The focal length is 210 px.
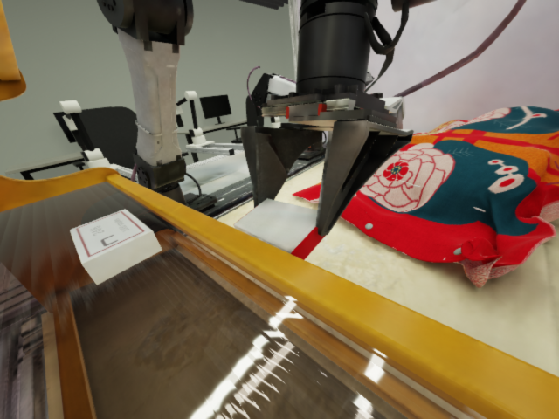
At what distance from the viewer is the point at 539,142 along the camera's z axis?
1.162ft

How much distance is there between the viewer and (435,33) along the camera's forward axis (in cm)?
72.3

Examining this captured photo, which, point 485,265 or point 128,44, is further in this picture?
point 128,44

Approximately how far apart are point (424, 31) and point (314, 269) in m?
1.035

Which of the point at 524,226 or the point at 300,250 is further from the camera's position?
the point at 524,226

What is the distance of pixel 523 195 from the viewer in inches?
11.08

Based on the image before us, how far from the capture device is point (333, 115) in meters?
0.130

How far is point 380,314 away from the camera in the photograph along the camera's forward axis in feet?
0.224

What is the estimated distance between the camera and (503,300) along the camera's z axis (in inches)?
9.20

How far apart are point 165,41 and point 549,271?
1.882 ft

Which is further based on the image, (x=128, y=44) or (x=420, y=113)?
(x=420, y=113)

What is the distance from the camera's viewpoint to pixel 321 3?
5.84 inches

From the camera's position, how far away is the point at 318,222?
0.504 feet

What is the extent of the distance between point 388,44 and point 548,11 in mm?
869

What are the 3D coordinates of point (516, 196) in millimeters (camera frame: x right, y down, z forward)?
(317, -17, 285)

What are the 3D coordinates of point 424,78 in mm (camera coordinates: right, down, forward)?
(538, -486, 793)

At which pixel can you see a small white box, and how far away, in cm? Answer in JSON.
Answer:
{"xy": [109, 248], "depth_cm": 11.1}

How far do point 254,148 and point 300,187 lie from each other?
42.7cm
